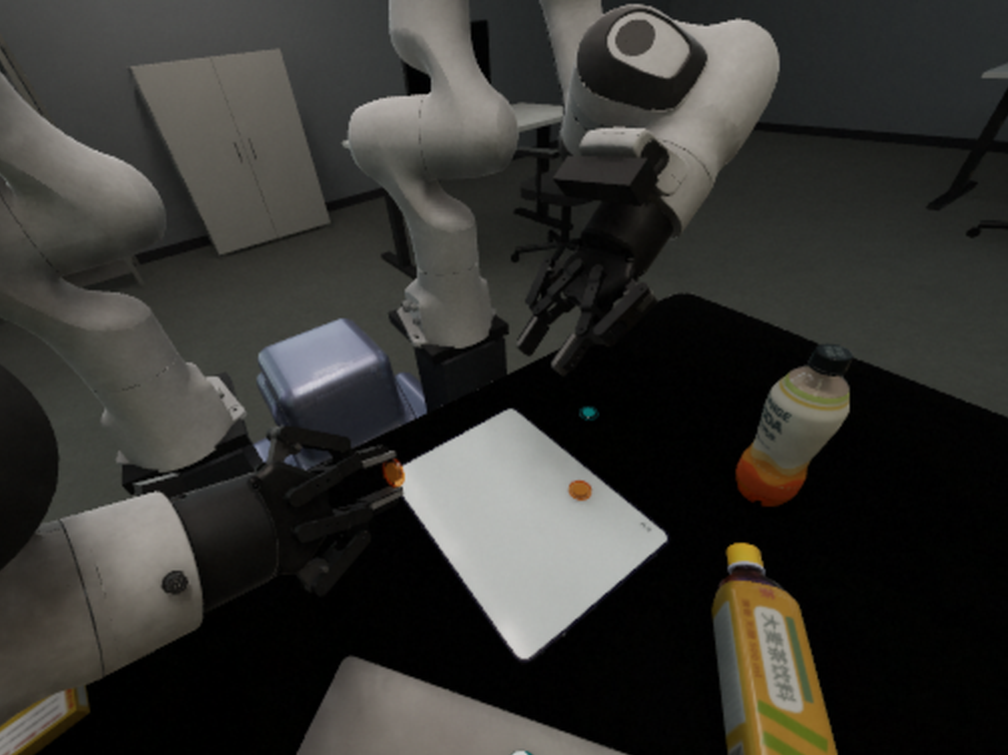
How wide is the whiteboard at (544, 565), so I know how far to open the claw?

29.2 cm

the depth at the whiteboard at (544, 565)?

48.8 cm

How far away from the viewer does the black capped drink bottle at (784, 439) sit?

45.0 cm

